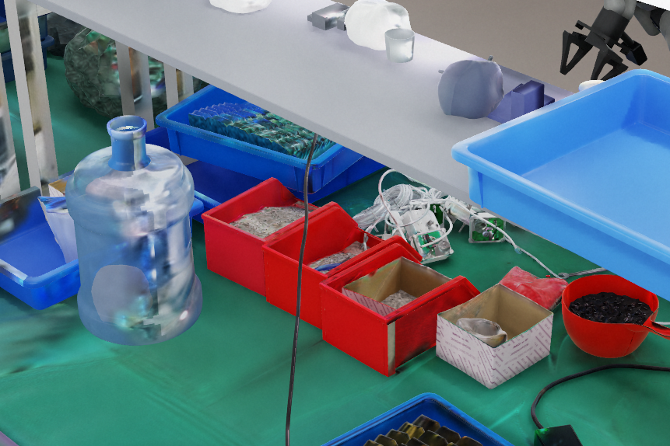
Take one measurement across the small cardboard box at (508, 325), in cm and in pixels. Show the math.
Physical span ≈ 18.2 cm
Edges: (446, 361), (543, 306)
Span in pixels = √((543 − 446)² + (361 − 306)²) = 112 px
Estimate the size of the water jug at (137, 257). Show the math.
Physical span ≈ 38.2 cm
Edges: (121, 115), (147, 344)
Span in pixels = √((147 − 121)² + (344 − 115)²) = 230 px
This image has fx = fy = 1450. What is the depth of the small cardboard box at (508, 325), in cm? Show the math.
Distance = focal length × physical span / span in pixels = 1450 × 18.2 / 112 = 235.6 cm
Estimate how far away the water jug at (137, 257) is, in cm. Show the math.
Distance = focal length × physical span / span in pixels = 1450 × 38.2 / 230 = 240.8 cm
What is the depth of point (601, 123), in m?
2.024
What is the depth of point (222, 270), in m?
2.613
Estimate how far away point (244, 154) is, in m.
2.763
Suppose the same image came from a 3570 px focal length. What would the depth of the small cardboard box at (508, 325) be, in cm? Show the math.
Distance = focal length × physical span / span in pixels = 3570 × 18.2 / 112 = 580.1 cm
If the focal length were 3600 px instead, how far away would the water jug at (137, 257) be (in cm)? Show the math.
Distance = focal length × physical span / span in pixels = 3600 × 38.2 / 230 = 597.9 cm
